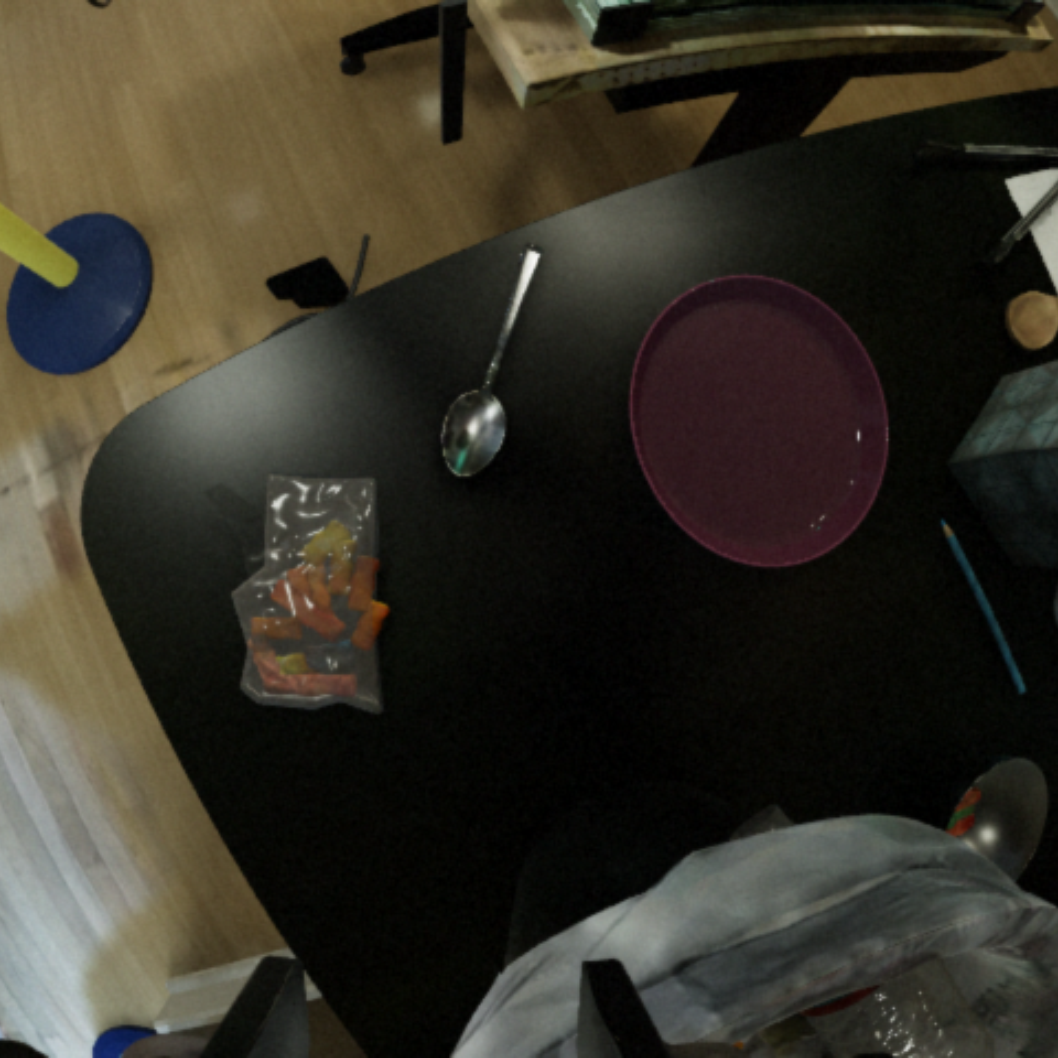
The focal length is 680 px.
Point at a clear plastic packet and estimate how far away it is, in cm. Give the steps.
Location: (292, 607)
Opposite edges: (288, 474), (313, 709)
Apparent span = sqrt((313 - 288)**2 + (709 - 474)**2) = 236 px
Real span ~ 14.0 cm
Distance from the camera = focal length * real span / apparent span = 680 * 14.0 / 236 = 40.3 cm
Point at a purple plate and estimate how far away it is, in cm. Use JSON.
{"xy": [735, 435], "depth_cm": 40.8}
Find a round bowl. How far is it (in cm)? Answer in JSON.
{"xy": [1017, 825], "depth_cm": 37.7}
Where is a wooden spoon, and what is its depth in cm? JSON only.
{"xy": [1032, 331], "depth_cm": 41.1}
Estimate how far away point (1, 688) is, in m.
1.12
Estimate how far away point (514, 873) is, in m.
0.41
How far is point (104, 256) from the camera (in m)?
1.10
